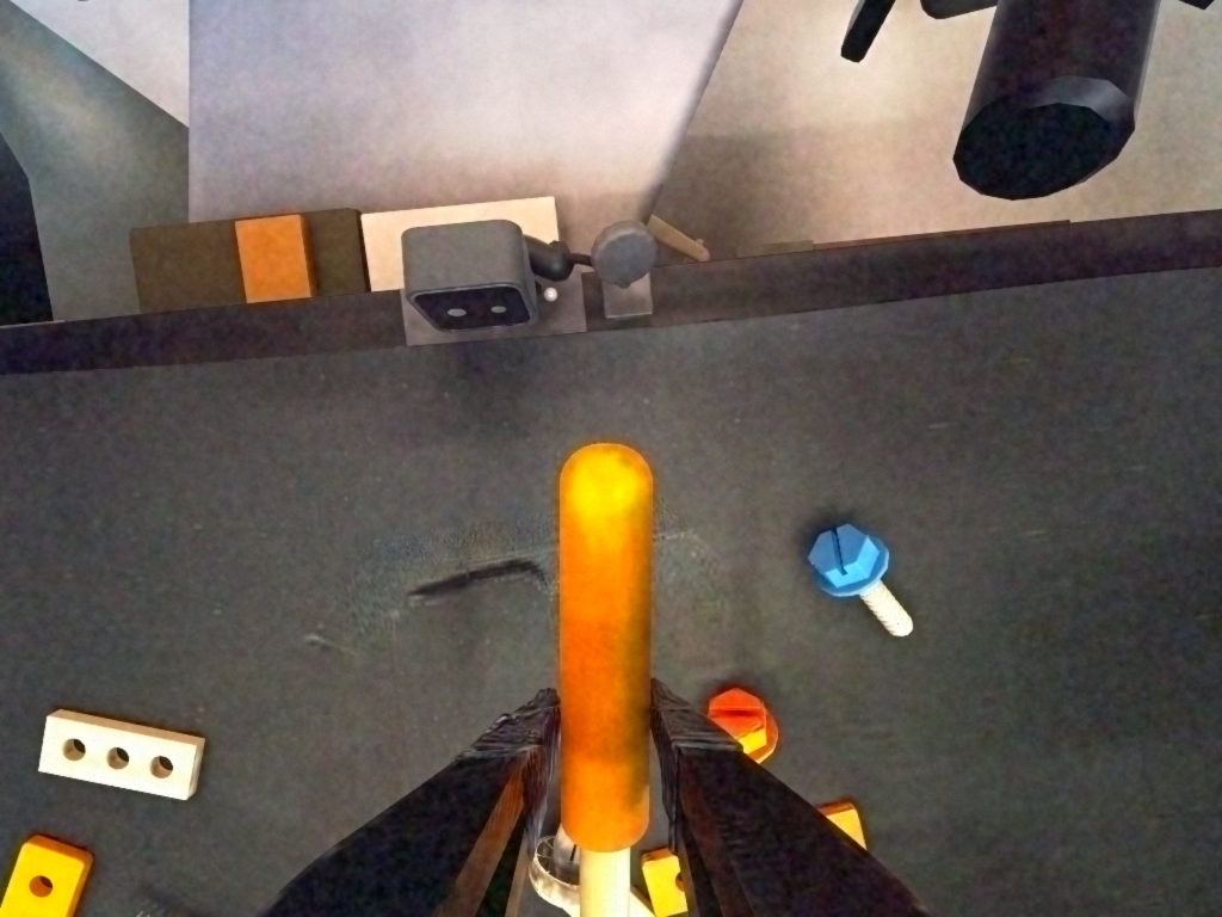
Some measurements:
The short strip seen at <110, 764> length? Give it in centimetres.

7.2

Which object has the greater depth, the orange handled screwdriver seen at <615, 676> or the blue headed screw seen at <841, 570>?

blue headed screw

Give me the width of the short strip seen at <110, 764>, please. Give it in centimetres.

2.9

